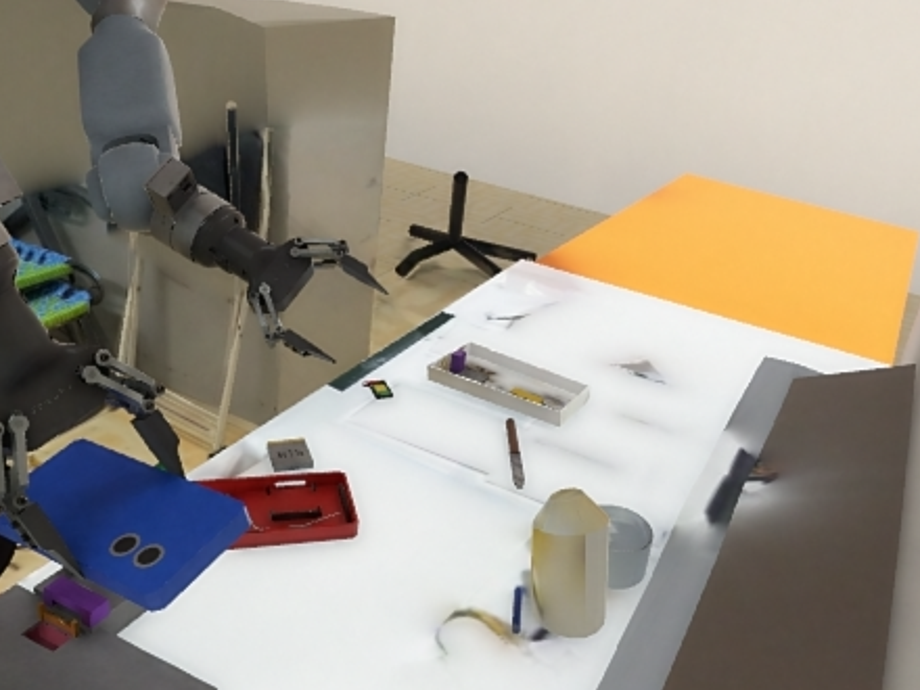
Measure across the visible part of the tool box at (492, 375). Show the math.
Physical size ≈ 18.2 cm
Endpoints: (440, 357), (581, 408)
Apparent size = √((581 - 440)² + (408 - 357)²) = 150 px
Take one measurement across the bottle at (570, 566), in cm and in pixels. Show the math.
Physical size ≈ 9.6 cm
Endpoints: (570, 523), (570, 637)
Apparent size = 637 - 523 = 114 px
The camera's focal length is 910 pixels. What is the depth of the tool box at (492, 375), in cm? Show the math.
Distance from the camera = focal length · physical size / apparent size = 910 · 18.2 / 150 = 110.4 cm
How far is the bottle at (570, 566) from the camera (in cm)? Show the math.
Distance from the camera = focal length · physical size / apparent size = 910 · 9.6 / 114 = 76.6 cm
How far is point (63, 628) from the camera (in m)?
0.647
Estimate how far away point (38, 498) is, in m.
0.613
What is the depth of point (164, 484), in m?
0.611
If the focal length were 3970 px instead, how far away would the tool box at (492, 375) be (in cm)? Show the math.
Distance from the camera = focal length · physical size / apparent size = 3970 · 18.2 / 150 = 481.7 cm
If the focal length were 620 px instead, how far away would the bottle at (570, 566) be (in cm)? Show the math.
Distance from the camera = focal length · physical size / apparent size = 620 · 9.6 / 114 = 52.2 cm
